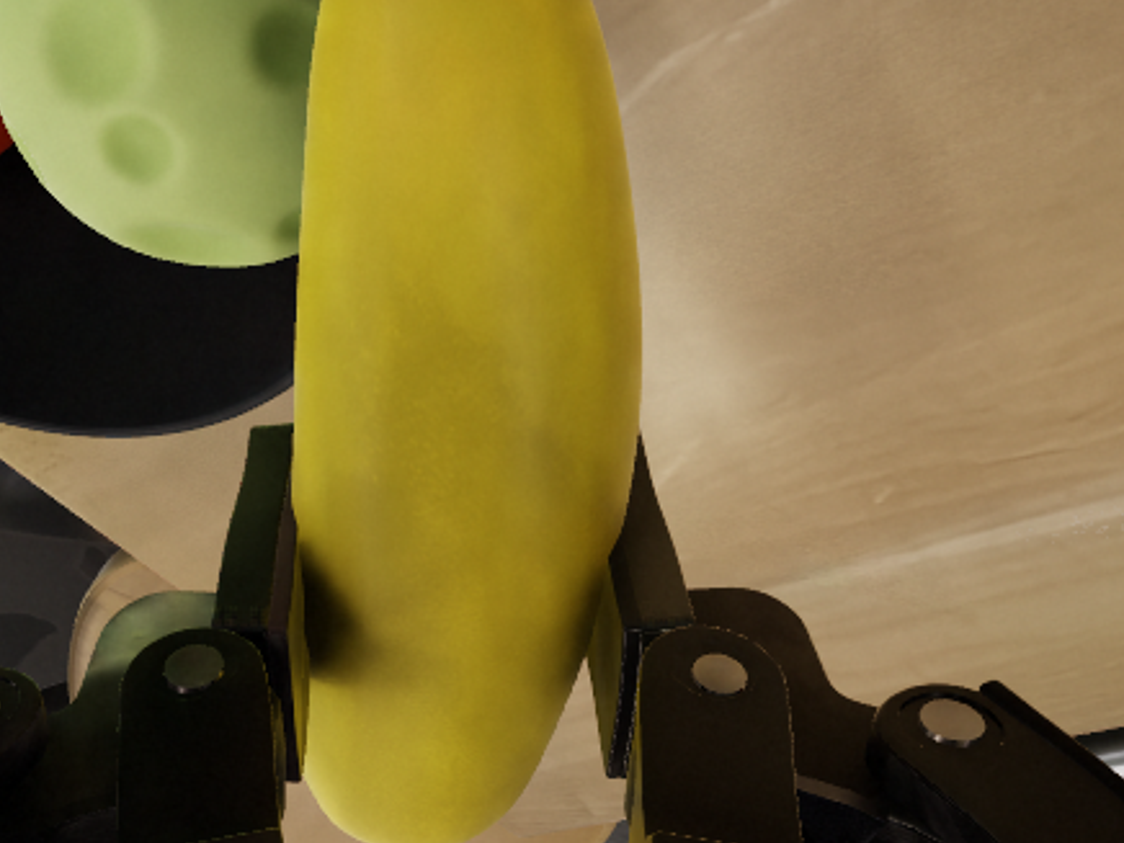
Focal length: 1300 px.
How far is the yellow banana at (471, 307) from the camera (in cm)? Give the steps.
Actual size ≈ 3.2 cm
Edges: (296, 303), (641, 311)
Apparent size = √((641 − 296)² + (311 − 303)²) = 345 px
Distance from the camera = focal length × actual size / apparent size = 1300 × 3.2 / 345 = 12.1 cm
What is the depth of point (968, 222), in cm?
21.7
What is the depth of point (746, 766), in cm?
10.7
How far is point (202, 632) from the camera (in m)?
0.12
